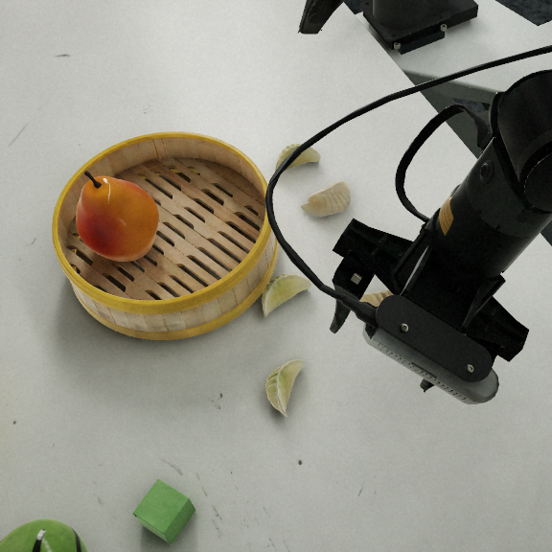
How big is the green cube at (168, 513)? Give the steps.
Actual size: about 4.4 cm
Endpoints: (144, 497), (185, 525)
Size in pixels = sqrt((185 - 144)^2 + (525 - 497)^2) = 50 px
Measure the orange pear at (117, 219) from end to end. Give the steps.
Actual size: about 7.7 cm
Endpoints: (76, 209), (157, 229)
Size in pixels = sqrt((157 - 76)^2 + (229 - 209)^2) = 83 px
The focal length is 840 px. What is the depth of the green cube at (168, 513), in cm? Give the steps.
Depth = focal length * actual size / size in pixels = 840 * 4.4 / 50 = 73.9 cm
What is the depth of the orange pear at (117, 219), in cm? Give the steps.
Depth = focal length * actual size / size in pixels = 840 * 7.7 / 83 = 77.9 cm
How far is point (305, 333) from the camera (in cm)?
83.2
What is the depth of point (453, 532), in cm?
72.5
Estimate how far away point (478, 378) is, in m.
0.487
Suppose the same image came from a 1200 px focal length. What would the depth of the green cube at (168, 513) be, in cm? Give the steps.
Depth = focal length * actual size / size in pixels = 1200 * 4.4 / 50 = 105.6 cm
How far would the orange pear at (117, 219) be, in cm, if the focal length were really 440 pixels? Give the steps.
Depth = focal length * actual size / size in pixels = 440 * 7.7 / 83 = 40.8 cm
